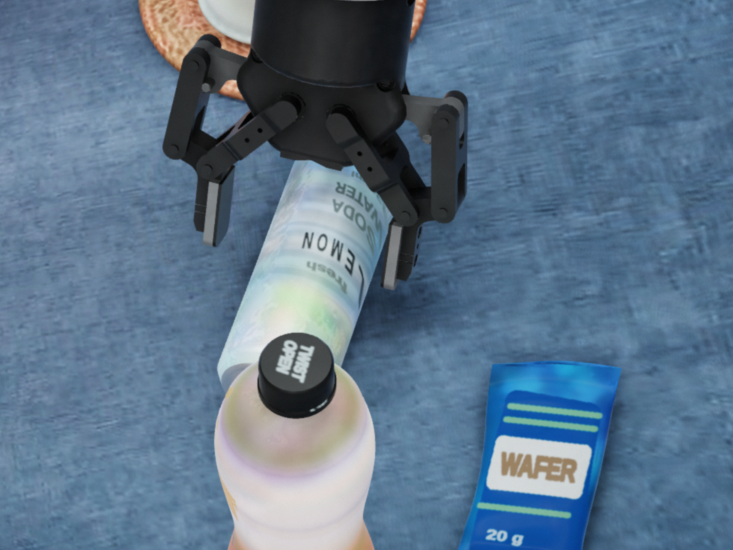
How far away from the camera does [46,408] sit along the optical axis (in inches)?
54.44

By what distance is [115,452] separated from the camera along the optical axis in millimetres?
1367

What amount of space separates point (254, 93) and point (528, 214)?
0.176 m

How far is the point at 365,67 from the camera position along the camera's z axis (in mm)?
1308

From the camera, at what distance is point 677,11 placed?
1.522 meters

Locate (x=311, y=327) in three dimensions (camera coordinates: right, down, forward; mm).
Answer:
(-26, 25, 1344)

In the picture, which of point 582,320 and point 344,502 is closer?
point 344,502

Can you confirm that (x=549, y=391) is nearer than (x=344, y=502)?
No

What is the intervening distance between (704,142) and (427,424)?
0.742 feet

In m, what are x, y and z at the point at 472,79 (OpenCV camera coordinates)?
(0.056, -0.104, 1.498)

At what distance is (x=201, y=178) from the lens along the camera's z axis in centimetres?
138.4

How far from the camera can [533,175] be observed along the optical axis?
145.9 centimetres

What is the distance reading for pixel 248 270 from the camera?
4.686 ft

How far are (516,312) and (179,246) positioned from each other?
176 mm

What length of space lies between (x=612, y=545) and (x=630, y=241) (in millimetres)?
178

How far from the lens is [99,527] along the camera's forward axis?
134.2 cm
